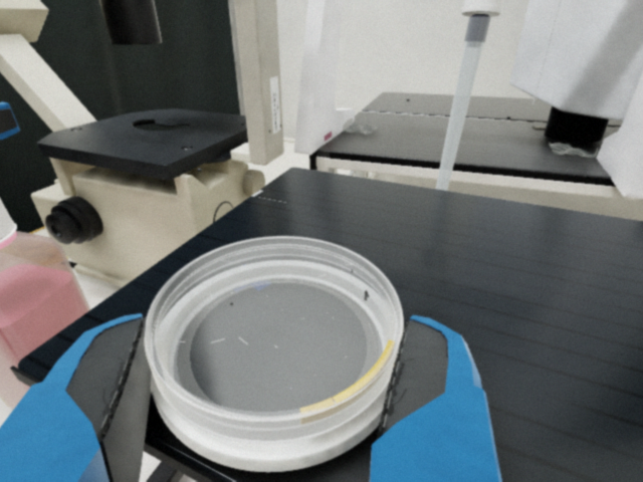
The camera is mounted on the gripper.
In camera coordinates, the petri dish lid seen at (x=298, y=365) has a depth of 0.11 m.
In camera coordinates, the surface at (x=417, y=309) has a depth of 0.16 m.
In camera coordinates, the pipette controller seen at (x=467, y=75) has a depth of 0.28 m.
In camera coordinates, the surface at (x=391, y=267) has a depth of 0.19 m.
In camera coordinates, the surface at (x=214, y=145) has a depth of 0.33 m.
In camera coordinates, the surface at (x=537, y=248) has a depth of 0.21 m.
